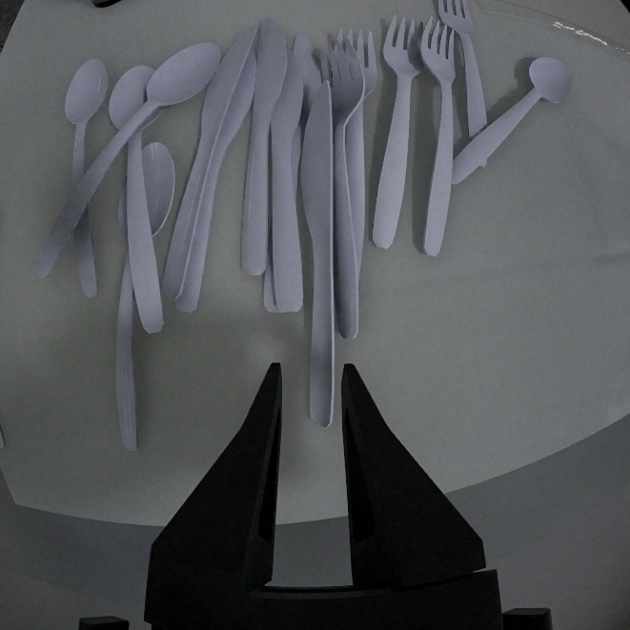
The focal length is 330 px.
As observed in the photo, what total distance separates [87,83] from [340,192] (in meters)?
0.174

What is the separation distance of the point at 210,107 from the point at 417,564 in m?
0.186

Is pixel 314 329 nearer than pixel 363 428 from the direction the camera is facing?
No

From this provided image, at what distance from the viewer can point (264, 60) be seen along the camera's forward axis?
13.6 centimetres

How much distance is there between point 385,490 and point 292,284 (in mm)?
89

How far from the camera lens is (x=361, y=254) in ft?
0.456

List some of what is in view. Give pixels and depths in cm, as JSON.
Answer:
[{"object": "white plastic spoon", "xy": [166, 79], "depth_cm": 13.2}, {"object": "white plastic fork", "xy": [464, 33], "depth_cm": 13.6}, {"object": "white plastic knife", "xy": [321, 152], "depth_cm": 13.0}]

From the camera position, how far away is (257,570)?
6.4cm

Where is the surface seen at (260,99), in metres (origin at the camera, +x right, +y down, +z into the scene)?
(-0.025, -0.104, 0.136)

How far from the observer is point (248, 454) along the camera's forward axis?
0.246ft

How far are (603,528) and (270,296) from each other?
192.9 centimetres

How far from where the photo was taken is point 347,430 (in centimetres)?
10.9

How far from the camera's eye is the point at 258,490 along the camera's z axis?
67 millimetres

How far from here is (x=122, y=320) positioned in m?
0.131

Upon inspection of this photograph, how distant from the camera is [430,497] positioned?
0.063m

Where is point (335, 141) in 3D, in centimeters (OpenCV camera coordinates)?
(0.9, -7.4, 12.9)

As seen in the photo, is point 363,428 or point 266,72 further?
point 266,72
